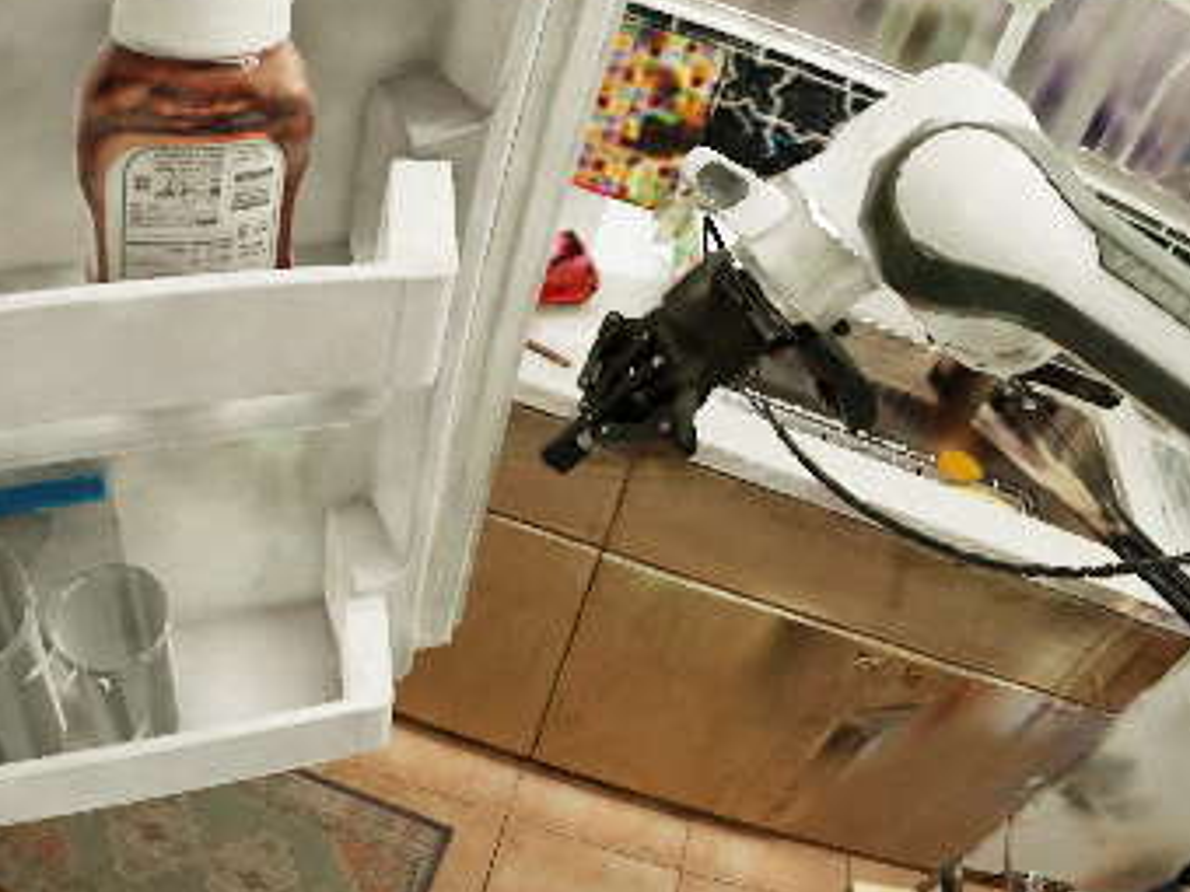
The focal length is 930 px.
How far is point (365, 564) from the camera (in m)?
0.463
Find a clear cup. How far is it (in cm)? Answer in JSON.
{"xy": [89, 610], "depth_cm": 39.7}
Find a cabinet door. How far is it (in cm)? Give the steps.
Location: (761, 697)
Edges: (567, 655), (825, 738)
Apparent span = √((825 − 567)² + (738 − 655)²) = 271 px
True span ≈ 45.4 cm
Depth = focal length × true span / apparent span = 930 × 45.4 / 271 = 155.8 cm
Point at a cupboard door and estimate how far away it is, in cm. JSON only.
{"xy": [936, 725], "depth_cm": 147.8}
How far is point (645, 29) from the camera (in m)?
1.419
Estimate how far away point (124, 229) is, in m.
0.228
